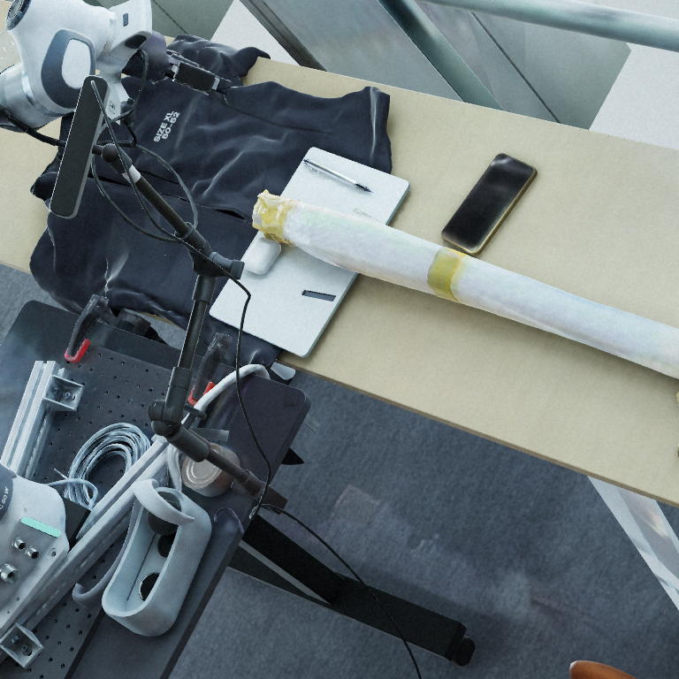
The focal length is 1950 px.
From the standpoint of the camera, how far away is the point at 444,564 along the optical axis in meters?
3.34

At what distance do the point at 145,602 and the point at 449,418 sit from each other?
47.0 centimetres

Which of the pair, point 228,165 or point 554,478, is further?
point 554,478

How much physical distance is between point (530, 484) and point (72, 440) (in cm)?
86.4

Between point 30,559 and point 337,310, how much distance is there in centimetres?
55.3

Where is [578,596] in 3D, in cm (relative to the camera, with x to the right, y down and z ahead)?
(39.0, 41.9, 318.2)

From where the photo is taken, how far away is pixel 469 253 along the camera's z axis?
8.881 feet

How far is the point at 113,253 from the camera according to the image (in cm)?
304.7

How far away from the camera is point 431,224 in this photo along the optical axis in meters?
2.77

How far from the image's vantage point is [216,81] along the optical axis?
2886 mm

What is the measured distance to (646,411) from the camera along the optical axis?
2.45 meters

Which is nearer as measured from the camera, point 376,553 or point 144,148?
point 144,148

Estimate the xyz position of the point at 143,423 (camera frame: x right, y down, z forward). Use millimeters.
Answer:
(-281, 120, 2799)

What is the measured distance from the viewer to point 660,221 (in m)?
2.57

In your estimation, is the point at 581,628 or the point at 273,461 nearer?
the point at 273,461

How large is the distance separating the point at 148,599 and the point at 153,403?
0.28 metres

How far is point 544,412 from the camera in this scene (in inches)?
99.38

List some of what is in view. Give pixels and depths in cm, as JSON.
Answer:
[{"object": "silver pen", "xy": [305, 160], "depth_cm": 290.6}, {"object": "light gray holder", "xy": [148, 559], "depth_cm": 265.4}, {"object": "phone", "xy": [491, 198], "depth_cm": 271.8}, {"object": "coiled gray cable", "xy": [141, 443], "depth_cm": 277.4}, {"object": "small white block", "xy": [269, 249], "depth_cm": 284.4}]
